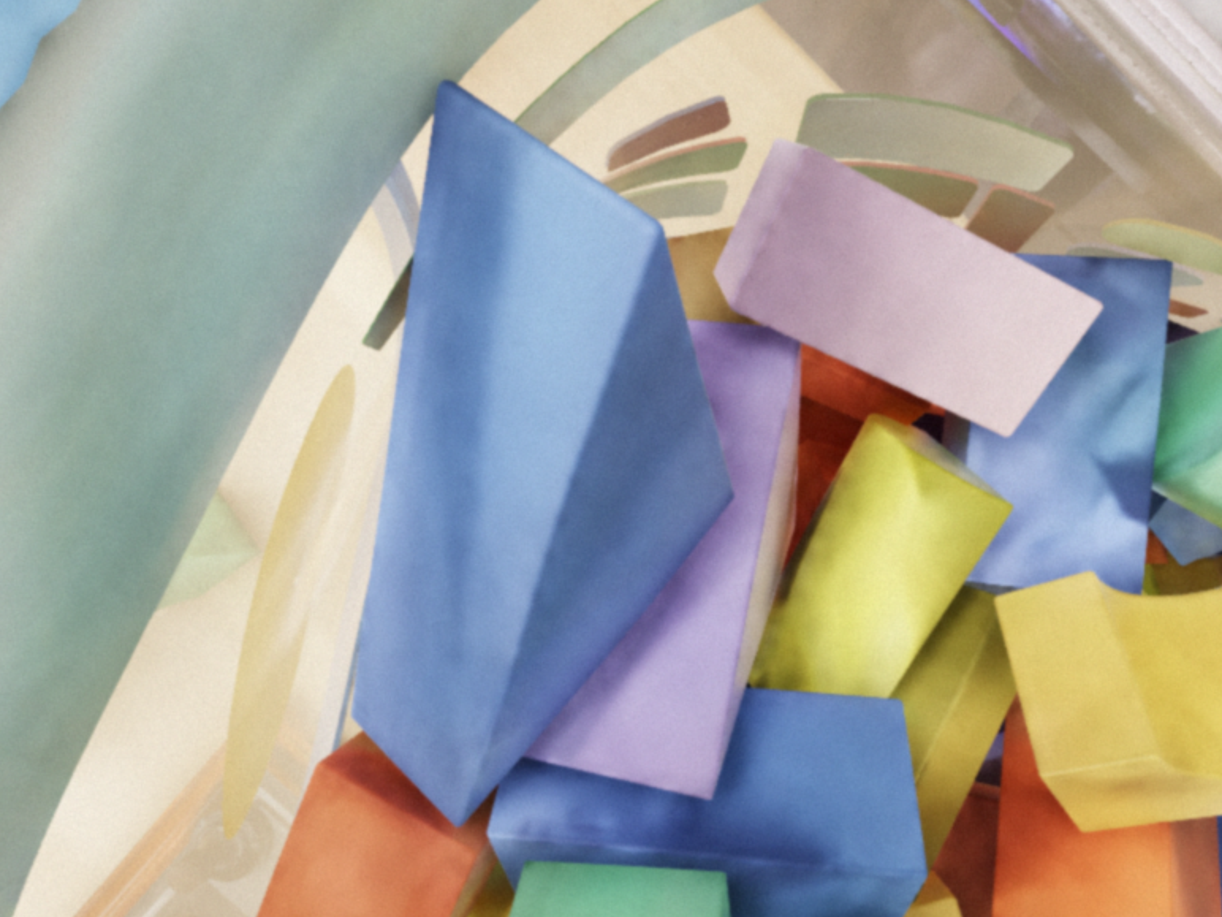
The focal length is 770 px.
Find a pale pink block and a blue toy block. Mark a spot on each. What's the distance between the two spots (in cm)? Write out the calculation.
Pale pink block: pixel (986, 333), depth ≈ 13.9 cm
Blue toy block: pixel (603, 466), depth ≈ 9.2 cm
Difference in the image plane ≈ 7.3 cm
Depth difference = 13.9 − 9.2 = 4.7 cm
Total distance = √(difference in the image plane² + depth difference²) = √(7.3² + 4.7²) = 8.7 cm
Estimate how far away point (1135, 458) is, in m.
0.162
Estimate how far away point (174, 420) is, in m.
0.078
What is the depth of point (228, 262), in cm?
7.2
